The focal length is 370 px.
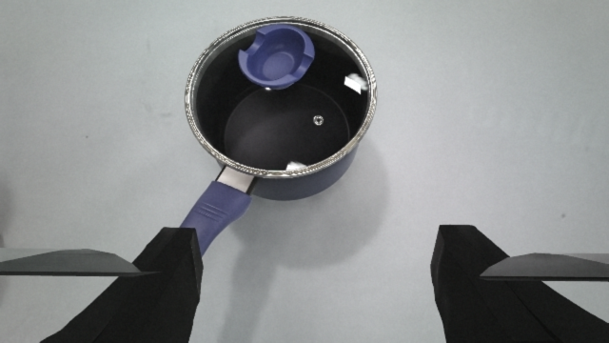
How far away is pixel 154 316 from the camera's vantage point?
9.4 centimetres

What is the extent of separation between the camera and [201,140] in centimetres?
30.4

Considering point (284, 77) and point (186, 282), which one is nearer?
point (186, 282)

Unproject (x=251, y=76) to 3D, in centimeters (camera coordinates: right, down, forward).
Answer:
(-3.9, -7.0, 27.4)

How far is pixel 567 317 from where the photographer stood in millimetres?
88

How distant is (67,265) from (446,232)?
125 mm

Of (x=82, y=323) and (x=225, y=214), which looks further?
(x=225, y=214)

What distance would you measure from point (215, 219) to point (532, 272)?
0.270 metres

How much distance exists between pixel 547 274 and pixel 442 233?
0.382ft

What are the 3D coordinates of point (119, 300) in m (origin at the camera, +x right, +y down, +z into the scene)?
(-0.048, 0.034, 0.097)

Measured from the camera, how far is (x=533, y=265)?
0.016 metres

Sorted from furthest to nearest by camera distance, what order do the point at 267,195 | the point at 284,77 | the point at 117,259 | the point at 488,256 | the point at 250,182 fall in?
the point at 267,195
the point at 250,182
the point at 284,77
the point at 488,256
the point at 117,259

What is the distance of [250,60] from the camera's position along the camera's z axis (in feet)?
0.943

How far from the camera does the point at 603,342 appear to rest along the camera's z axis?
79mm

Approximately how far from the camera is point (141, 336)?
0.087m

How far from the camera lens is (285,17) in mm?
355

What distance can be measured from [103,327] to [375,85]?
28.2 cm
